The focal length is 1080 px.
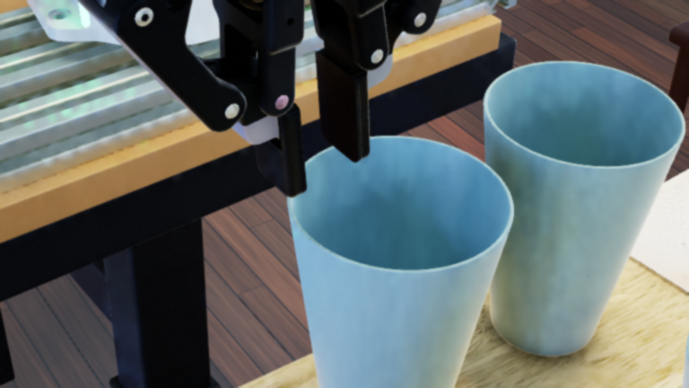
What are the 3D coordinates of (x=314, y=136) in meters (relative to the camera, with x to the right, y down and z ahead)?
(-0.024, -0.045, 0.851)

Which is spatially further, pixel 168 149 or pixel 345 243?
pixel 168 149

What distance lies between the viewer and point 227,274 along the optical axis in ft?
6.368

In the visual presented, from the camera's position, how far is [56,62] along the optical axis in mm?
764

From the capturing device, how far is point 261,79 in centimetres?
32.6

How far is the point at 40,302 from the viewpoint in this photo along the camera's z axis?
6.120 feet

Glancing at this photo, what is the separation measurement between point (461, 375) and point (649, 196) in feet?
0.414

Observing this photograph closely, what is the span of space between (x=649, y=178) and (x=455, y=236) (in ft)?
0.277

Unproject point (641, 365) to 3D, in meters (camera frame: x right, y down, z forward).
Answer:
(0.146, 0.084, 0.528)

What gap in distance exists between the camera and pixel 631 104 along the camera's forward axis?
1.657ft

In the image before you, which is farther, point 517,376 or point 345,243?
point 517,376

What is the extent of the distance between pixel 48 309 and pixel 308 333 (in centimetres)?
44.8

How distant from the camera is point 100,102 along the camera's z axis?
72.4cm

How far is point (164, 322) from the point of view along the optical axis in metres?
0.897

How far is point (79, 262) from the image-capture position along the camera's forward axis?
76.1cm

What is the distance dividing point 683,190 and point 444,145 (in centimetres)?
25.3

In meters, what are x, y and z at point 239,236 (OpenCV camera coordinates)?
(-0.197, 0.080, 2.028)

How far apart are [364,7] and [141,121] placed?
1.484 feet

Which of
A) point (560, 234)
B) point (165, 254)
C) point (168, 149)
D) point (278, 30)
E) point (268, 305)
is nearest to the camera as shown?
point (278, 30)

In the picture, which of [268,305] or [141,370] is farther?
[268,305]

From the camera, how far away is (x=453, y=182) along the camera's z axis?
1.486ft

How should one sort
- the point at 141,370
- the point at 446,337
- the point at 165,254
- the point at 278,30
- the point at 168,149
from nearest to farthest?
the point at 278,30 < the point at 446,337 < the point at 168,149 < the point at 165,254 < the point at 141,370
